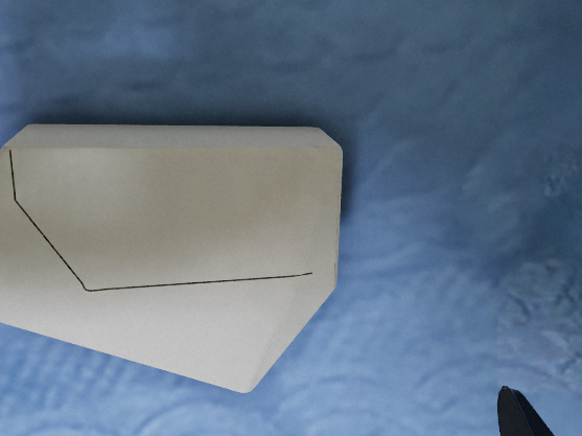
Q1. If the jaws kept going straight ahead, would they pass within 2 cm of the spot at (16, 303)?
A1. Nope

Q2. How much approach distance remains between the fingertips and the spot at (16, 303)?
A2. 0.9 in

